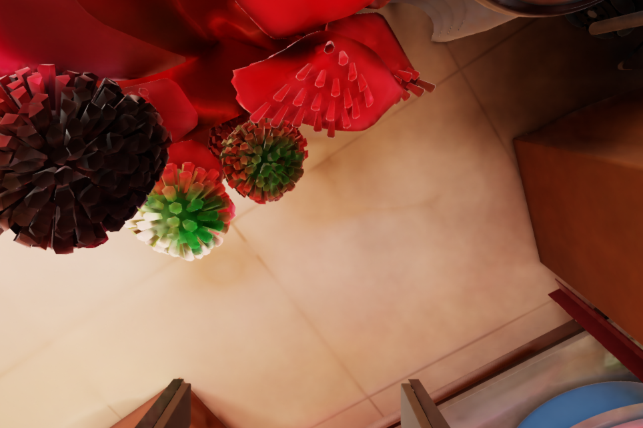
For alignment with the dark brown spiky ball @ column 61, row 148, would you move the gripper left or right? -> left
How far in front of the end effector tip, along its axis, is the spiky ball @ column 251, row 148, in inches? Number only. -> 9.6
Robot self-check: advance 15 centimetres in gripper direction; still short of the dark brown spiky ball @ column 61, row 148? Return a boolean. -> false
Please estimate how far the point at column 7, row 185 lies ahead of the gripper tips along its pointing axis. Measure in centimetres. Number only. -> 6.2
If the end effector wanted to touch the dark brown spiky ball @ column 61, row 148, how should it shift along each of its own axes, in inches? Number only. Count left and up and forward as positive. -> 5.2, 3.9, 2.9
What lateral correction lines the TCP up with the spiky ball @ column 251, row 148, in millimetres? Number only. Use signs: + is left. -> 55
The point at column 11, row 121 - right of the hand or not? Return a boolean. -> false
